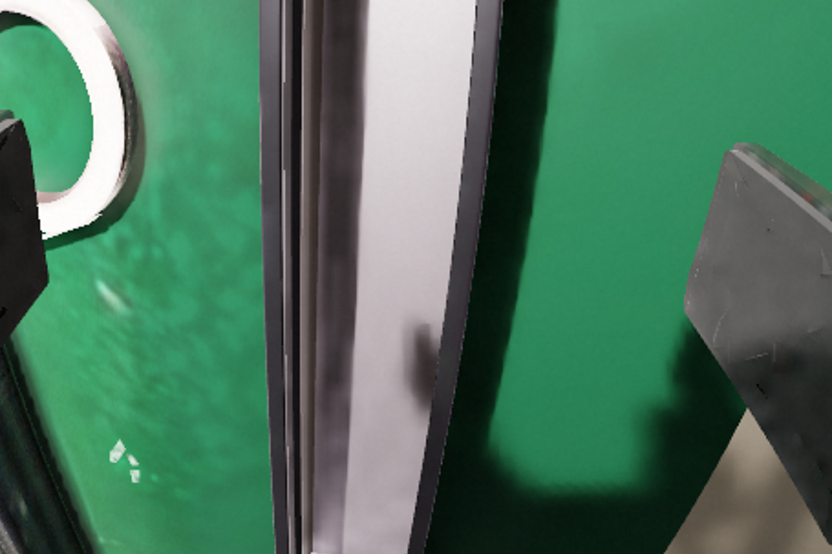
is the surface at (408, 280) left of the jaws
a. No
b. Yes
a.
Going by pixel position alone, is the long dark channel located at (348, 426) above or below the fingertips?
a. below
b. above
a.
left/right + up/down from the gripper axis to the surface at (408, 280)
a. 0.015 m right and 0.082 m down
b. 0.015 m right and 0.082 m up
a.
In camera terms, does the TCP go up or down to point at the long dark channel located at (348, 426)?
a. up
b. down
b.
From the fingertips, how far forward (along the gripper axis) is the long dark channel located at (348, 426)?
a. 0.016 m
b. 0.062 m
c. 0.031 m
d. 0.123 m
d.
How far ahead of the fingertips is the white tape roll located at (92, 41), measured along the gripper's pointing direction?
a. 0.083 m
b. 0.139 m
b.
